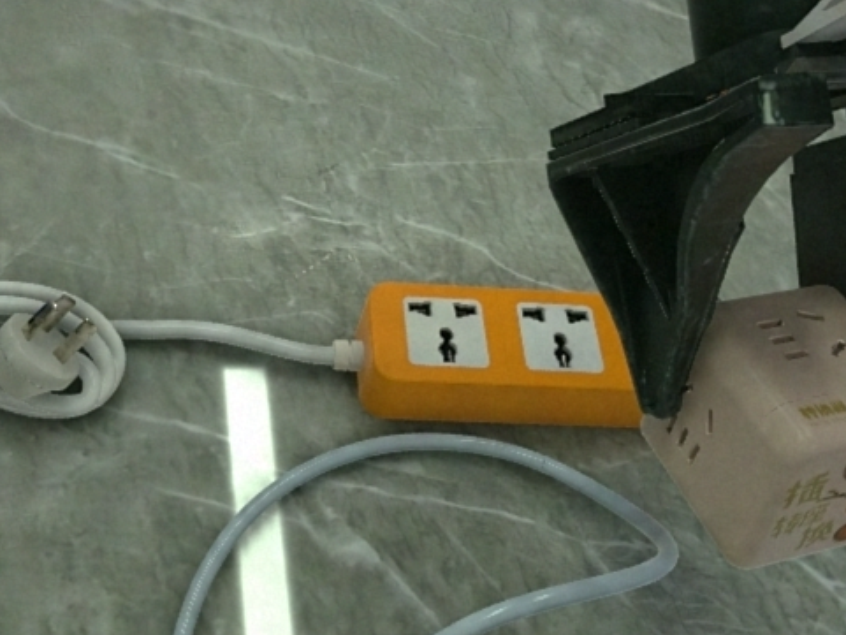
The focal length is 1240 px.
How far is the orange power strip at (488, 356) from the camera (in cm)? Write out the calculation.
Physical size ~ 5.7 cm
Endpoints: (485, 421), (492, 288)
Size in the image = sqrt((492 - 485)**2 + (421 - 288)**2) = 133 px
Distance from the camera = focal length * physical size / size in the image = 1240 * 5.7 / 133 = 53.1 cm
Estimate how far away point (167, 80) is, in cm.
61.7
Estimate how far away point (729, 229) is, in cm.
32.4
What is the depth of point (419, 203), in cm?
59.6
